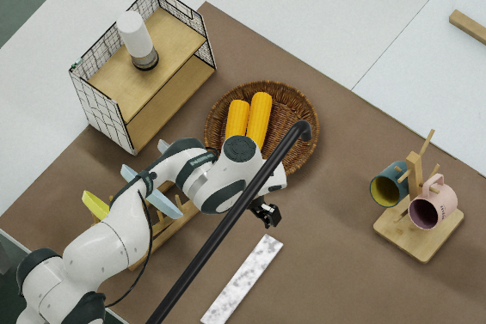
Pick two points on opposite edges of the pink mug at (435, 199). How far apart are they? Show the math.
Physical size ≈ 11.8 cm
Edge pixels: (411, 220), (450, 187)
Size in pixels = √((450 - 411)² + (220 - 187)²) = 51 px
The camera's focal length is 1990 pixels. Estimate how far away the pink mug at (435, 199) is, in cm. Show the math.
Distance from the camera = focal length · physical size / size in pixels = 1990 · 11.8 / 51 = 460.4 cm
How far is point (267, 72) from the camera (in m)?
4.95
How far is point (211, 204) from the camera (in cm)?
418.0
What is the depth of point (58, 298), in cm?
405.7
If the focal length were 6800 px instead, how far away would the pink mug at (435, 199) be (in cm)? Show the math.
Distance from the camera = focal length · physical size / size in pixels = 6800 · 11.8 / 51 = 1573.3 cm
